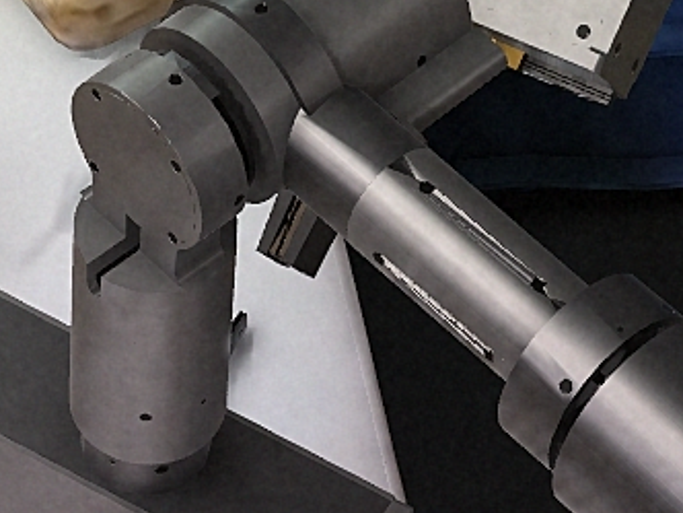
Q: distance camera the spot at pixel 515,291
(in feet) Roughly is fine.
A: Around 4 feet.
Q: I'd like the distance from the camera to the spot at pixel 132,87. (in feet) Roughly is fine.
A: Around 5 feet.
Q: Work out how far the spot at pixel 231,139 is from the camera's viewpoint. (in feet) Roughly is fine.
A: Around 5 feet.
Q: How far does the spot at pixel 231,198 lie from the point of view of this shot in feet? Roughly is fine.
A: Around 5 feet.
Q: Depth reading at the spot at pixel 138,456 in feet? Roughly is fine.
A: Around 5 feet.
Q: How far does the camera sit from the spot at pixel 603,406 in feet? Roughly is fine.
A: Around 4 feet.
